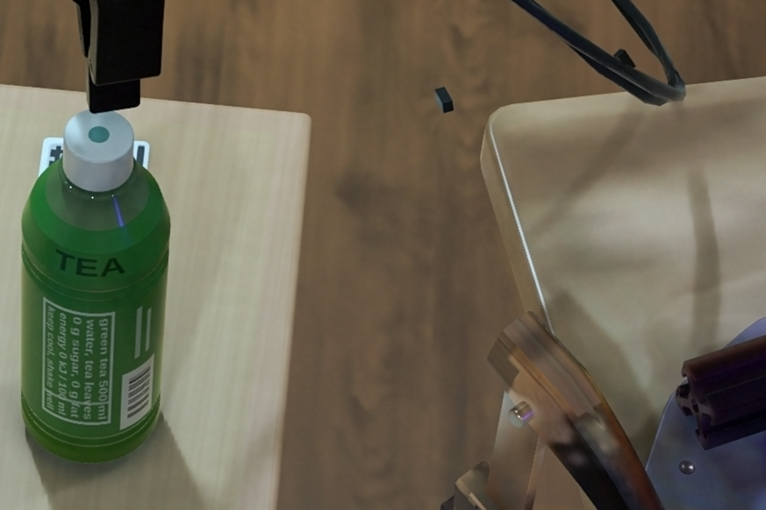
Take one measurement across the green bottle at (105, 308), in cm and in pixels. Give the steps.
True size ≈ 6.4 cm
Edges: (21, 306), (165, 311)
Size in the image = √((165 − 21)² + (311 − 306)²) = 144 px
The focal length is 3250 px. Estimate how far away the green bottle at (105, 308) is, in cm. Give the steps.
Depth = focal length × true size / size in the image = 3250 × 6.4 / 144 = 144.4 cm
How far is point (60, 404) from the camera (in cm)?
146.9
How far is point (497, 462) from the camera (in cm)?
118.5
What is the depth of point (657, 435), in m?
1.178
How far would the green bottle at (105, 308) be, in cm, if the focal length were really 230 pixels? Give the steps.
Depth = focal length × true size / size in the image = 230 × 6.4 / 144 = 10.2 cm
